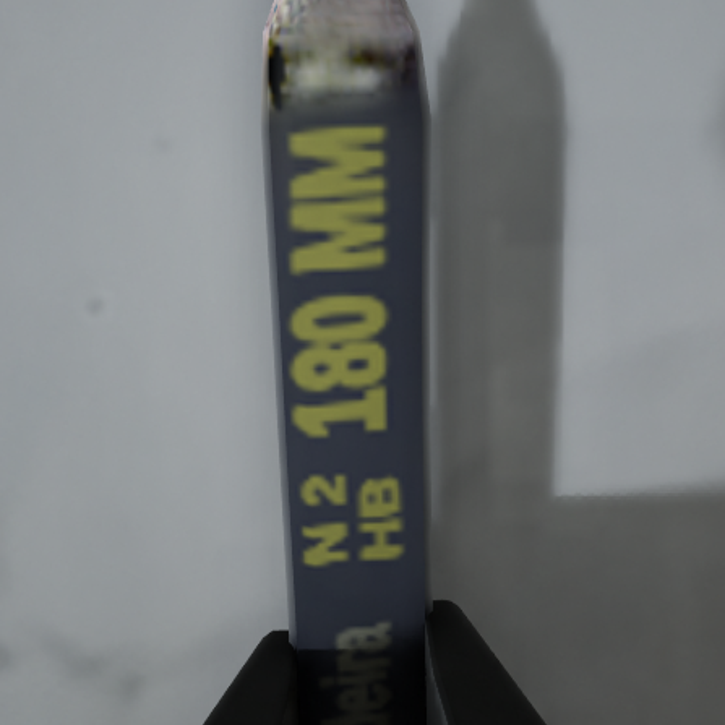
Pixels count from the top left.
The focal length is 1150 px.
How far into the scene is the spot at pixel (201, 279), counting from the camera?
5.2 inches
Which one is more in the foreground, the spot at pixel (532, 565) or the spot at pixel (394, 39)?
the spot at pixel (394, 39)
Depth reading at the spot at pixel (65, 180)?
5.0 inches
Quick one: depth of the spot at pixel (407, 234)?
3.6 inches
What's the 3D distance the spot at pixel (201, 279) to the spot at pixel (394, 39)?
2.1 inches
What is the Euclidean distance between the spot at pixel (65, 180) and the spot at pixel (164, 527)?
1.7 inches
